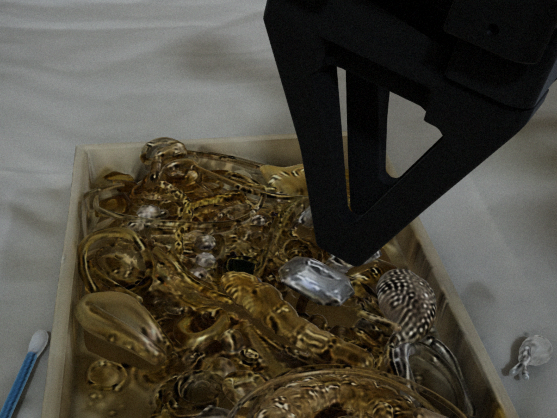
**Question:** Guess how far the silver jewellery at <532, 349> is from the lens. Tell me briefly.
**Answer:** Its depth is about 267 mm.

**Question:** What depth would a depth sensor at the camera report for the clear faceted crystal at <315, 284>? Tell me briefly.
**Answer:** 278 mm from the camera.

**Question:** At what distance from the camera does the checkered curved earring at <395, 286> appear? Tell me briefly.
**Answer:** Estimated at 271 mm.

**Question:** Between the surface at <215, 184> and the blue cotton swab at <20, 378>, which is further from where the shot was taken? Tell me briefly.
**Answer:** The surface at <215, 184> is more distant.

